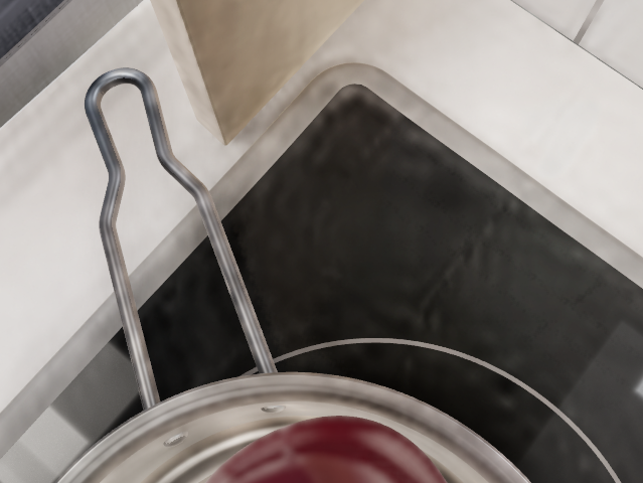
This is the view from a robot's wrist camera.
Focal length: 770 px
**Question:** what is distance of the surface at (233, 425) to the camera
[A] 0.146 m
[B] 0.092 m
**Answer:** A

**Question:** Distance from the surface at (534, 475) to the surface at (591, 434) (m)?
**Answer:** 0.014 m

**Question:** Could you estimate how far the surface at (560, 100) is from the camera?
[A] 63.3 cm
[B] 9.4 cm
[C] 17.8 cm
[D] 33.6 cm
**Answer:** C

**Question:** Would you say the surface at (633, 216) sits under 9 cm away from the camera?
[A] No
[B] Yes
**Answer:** A

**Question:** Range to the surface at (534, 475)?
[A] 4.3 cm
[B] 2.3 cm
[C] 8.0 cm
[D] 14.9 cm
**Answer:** D

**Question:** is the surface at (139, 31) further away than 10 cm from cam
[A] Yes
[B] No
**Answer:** A

